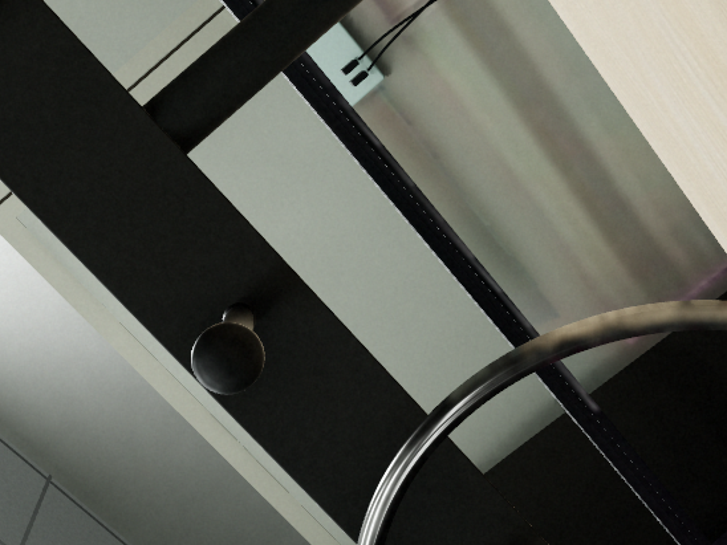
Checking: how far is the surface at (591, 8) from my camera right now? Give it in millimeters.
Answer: 384 mm
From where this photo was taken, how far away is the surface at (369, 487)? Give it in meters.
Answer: 0.145 m
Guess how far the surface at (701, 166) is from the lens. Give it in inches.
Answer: 16.2 in
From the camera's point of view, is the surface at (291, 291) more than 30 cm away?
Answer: no
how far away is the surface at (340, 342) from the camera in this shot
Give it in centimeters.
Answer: 14.3 cm
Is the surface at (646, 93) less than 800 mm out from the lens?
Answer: yes
